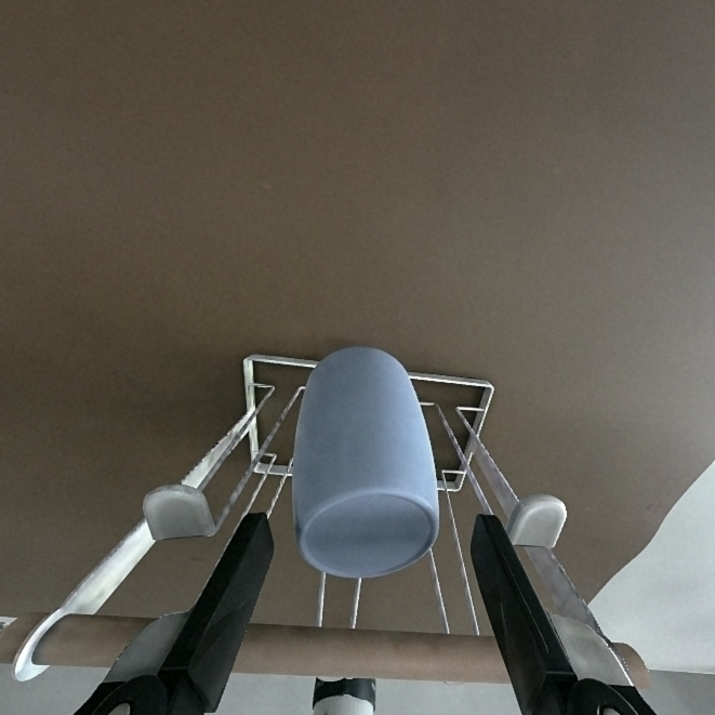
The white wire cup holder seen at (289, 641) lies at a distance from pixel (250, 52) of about 316 millimetres.
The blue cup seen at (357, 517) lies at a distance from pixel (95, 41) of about 314 millimetres.
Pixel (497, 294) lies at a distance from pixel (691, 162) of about 153 millimetres.
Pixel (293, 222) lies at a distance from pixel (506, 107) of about 166 millimetres.
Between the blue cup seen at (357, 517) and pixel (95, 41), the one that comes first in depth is the blue cup seen at (357, 517).
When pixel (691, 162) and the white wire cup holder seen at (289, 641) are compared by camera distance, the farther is pixel (691, 162).
